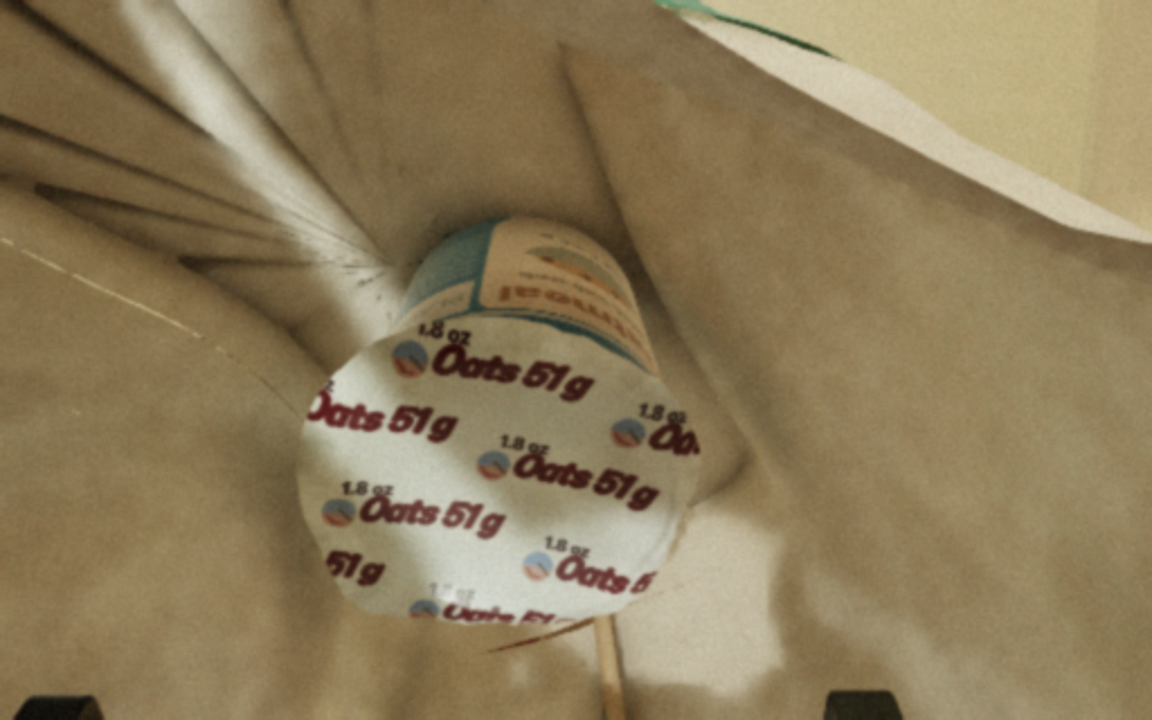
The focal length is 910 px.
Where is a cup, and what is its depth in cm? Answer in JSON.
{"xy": [489, 372], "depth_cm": 20.1}
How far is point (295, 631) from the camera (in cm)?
24.1
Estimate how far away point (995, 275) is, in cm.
10.4
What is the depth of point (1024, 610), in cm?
13.1
